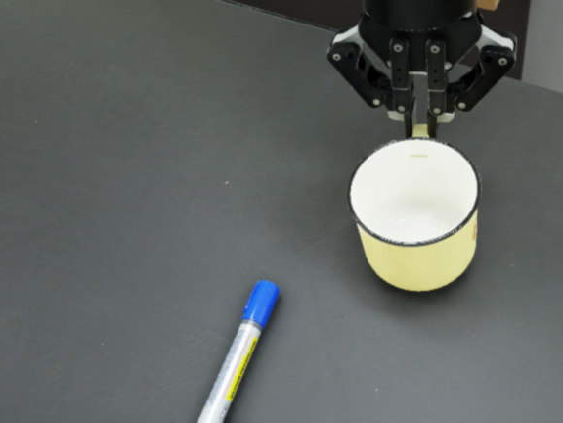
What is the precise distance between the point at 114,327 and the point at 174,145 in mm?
192

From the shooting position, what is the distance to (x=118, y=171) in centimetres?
68.7

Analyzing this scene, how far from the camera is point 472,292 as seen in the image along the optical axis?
0.544 metres

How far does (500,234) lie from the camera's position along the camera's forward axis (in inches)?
22.33

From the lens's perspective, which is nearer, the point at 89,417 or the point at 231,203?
the point at 89,417

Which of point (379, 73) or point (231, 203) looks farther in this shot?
point (231, 203)

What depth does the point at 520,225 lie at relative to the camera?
568 mm

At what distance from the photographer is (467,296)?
0.543 metres

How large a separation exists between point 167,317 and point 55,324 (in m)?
0.099

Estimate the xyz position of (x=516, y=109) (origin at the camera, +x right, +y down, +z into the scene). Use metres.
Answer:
(0.213, -0.093, 0.635)

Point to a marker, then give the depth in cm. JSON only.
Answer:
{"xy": [241, 350], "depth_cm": 53.8}

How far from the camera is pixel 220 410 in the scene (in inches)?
20.33

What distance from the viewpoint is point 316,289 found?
1.880ft

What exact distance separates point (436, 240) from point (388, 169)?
0.092m

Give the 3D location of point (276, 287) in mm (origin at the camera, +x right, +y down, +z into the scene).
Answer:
(-4, 60, 565)

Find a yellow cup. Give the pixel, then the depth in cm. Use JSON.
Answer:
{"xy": [435, 232], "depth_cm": 57.1}

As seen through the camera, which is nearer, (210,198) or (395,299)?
(395,299)

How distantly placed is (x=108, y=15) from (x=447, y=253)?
0.524 metres

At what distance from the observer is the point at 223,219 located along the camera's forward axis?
630 mm
